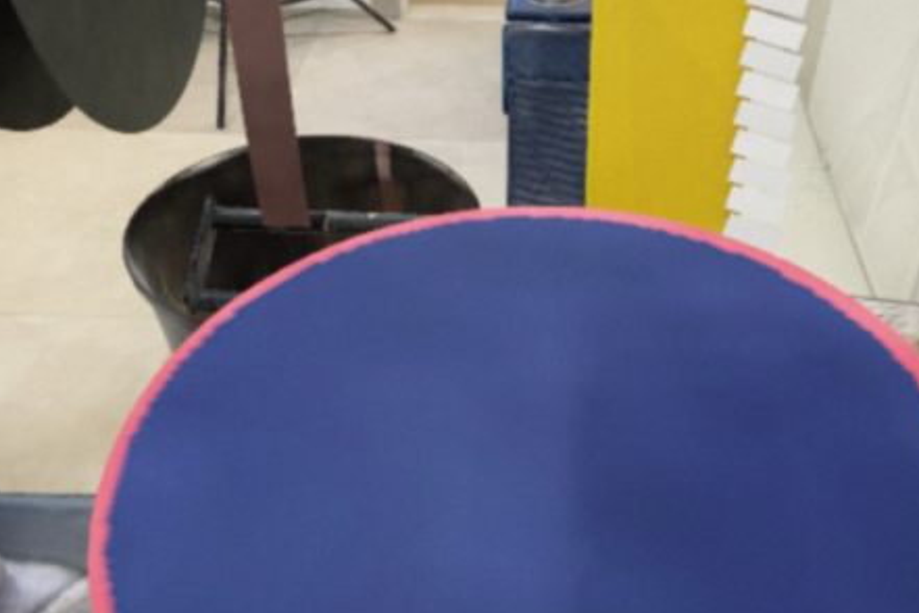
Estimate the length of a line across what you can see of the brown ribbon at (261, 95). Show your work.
Physical size ≈ 3.8 cm
Endpoints: (239, 99), (291, 92)
Size in pixels = √((291 − 239)² + (99 − 92)²) = 52 px
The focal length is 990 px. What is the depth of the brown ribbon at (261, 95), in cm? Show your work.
Depth = focal length × physical size / size in pixels = 990 × 3.8 / 52 = 72.3 cm
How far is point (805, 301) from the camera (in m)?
0.13
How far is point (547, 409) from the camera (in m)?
0.11
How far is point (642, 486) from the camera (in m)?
0.10
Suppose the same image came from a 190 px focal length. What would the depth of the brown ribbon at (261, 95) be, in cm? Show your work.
Depth = focal length × physical size / size in pixels = 190 × 3.8 / 52 = 13.9 cm
